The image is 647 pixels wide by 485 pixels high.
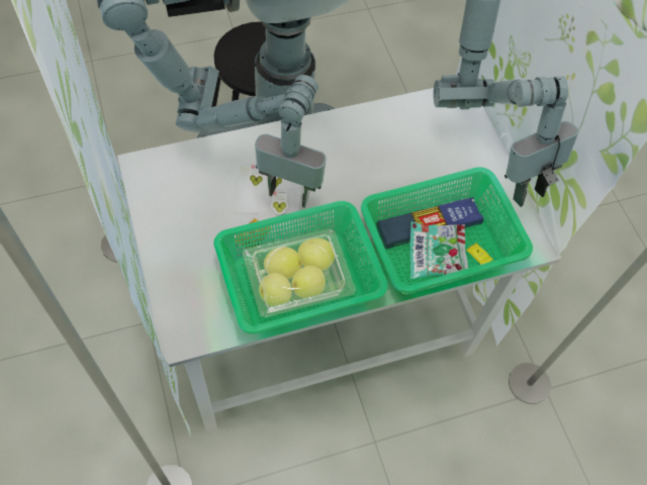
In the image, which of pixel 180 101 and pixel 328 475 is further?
pixel 328 475

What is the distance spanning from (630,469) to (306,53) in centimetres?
163.1

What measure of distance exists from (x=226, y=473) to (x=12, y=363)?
0.790 m

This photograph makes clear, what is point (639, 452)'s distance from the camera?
7.851ft

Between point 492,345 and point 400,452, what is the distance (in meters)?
0.494

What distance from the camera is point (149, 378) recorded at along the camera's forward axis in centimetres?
242.6

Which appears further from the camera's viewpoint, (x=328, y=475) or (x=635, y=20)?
(x=328, y=475)

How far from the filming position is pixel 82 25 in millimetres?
3152

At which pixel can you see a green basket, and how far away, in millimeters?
(478,184), 1888 millimeters

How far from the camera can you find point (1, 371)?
7.913ft

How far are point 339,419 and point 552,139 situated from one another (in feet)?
4.004

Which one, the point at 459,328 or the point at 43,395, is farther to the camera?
the point at 459,328

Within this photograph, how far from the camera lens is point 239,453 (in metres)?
2.325

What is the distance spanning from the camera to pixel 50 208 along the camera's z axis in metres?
2.714

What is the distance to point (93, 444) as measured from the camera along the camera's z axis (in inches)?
91.16

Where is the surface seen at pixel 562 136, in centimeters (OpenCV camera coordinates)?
(50.3, -22.2, 157.6)

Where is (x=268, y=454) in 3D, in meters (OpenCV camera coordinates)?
(-0.171, 0.658, 2.329)

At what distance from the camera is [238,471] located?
2.298 m
